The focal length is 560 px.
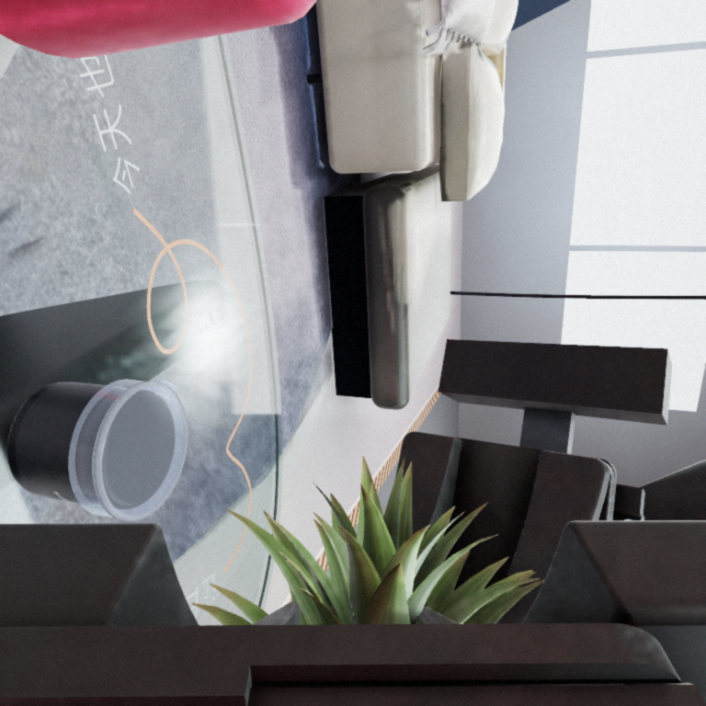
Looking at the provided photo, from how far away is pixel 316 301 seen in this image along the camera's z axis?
1.697m

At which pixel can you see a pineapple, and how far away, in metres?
(381, 565), 0.128 metres

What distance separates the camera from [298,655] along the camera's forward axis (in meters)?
0.037

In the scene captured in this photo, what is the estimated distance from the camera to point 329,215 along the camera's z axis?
171.6 centimetres

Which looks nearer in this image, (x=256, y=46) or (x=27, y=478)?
(x=27, y=478)

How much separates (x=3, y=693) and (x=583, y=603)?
0.141 ft

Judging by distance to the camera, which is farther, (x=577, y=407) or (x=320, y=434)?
(x=320, y=434)

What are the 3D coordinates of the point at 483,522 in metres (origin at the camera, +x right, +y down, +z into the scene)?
(0.047, 0.061, 0.201)

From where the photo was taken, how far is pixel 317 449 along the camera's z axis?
1801mm

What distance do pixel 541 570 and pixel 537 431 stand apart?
0.292 ft

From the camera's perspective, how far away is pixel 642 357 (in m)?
0.214

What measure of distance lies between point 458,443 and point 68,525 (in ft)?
0.562

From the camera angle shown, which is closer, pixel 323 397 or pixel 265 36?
pixel 265 36

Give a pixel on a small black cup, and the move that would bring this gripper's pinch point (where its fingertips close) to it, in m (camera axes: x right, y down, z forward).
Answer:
(116, 449), offset (-0.109, -0.026, 0.107)

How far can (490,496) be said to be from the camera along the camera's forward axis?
202 mm

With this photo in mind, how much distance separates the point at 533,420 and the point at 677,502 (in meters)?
0.067

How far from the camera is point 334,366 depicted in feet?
6.253

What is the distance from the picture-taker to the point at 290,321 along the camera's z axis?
1.515 m

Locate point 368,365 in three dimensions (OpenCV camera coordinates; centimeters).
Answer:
(5.1, 4.1, 186.4)
